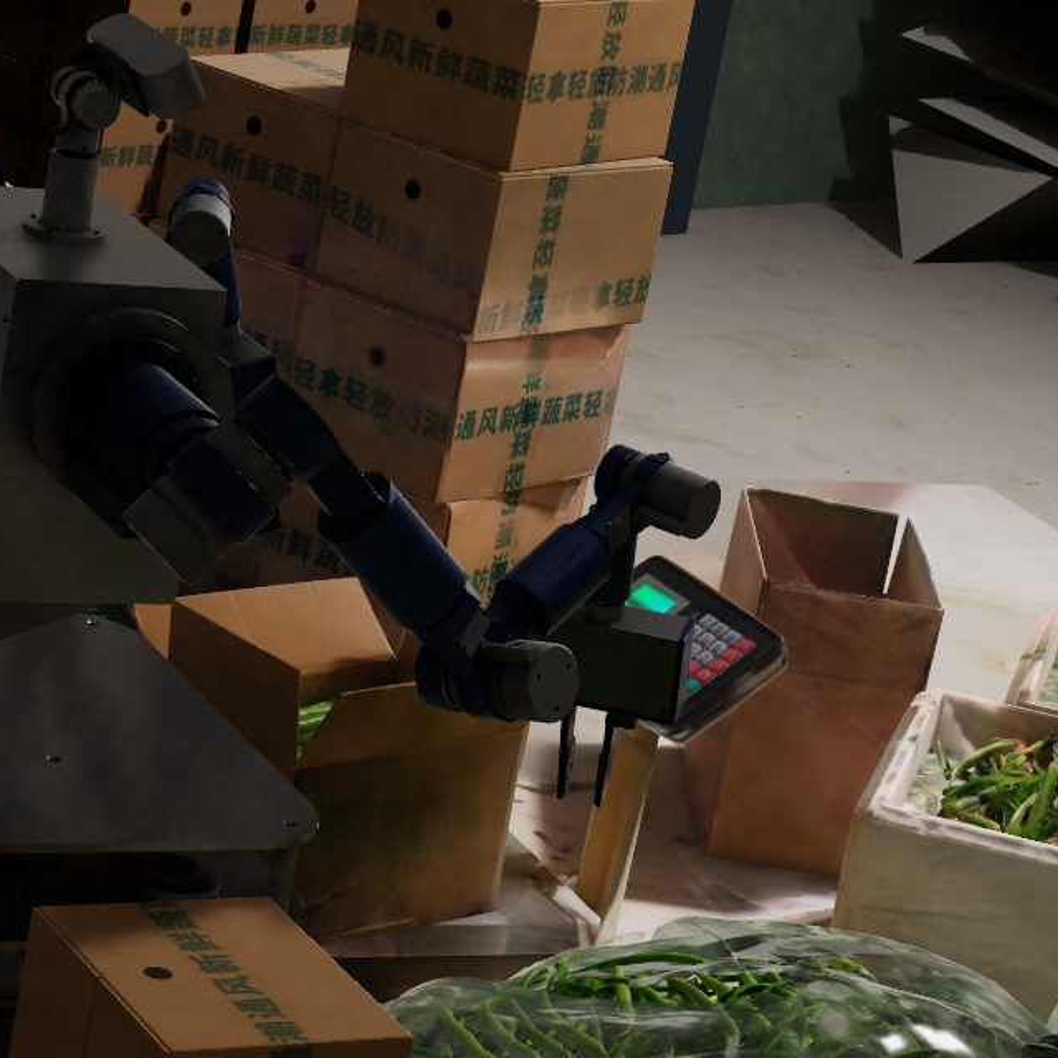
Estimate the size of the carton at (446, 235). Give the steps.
Real size ~ 36.1 cm
Edge pixels: (324, 219), (654, 262)
Size in the image = sqrt((654 - 324)**2 + (262 - 219)**2) = 333 px
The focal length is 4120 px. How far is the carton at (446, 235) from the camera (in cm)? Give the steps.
Distance = focal length * real size / size in the image = 4120 * 36.1 / 333 = 446.6 cm
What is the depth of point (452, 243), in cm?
423.1
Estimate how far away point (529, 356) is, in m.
4.33
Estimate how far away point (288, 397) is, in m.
3.02
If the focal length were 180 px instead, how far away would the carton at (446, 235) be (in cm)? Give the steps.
Distance = focal length * real size / size in the image = 180 * 36.1 / 333 = 19.5 cm
